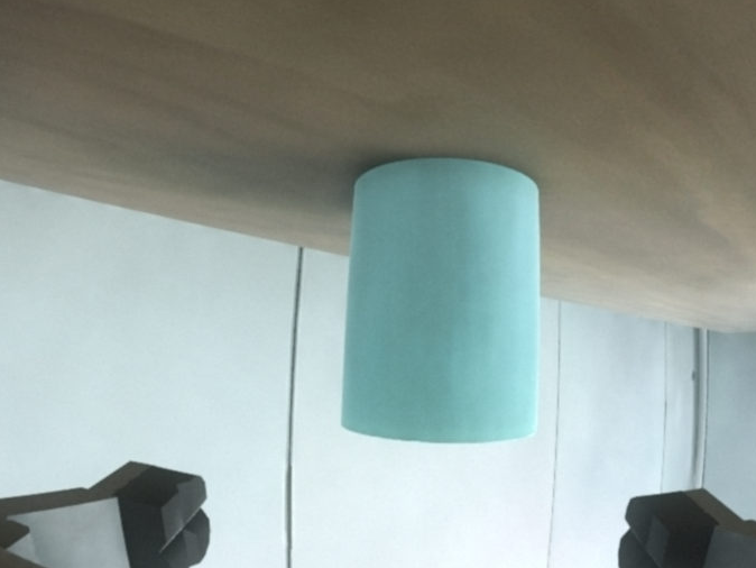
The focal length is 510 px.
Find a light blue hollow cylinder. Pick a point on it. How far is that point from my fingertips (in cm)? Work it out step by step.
Where the fingertips would meet: pixel (415, 530), depth ≈ 8.2 cm
Light blue hollow cylinder: pixel (411, 278), depth ≈ 13.9 cm
Ahead = object depth - fingertip depth = 13.9 - 8.2 = 5.7 cm
Right of the fingertips ≈ -0.2 cm
Down from the fingertips ≈ -4.3 cm
Distance = √(ahead² + right² + down²) = √(5.7² + (-0.2)² + (-4.3)²) = 7.1 cm
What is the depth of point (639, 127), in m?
0.118
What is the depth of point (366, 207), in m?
0.155
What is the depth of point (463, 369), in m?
0.133
